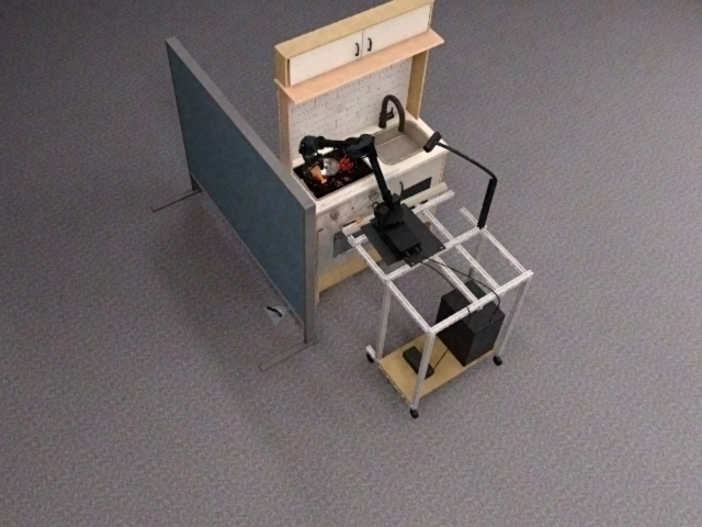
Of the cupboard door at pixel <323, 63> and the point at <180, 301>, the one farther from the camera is the point at <180, 301>.
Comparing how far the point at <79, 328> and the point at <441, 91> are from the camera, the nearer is the point at <79, 328>.
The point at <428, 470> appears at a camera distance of 10 feet.
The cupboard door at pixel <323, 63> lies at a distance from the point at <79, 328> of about 5 feet.
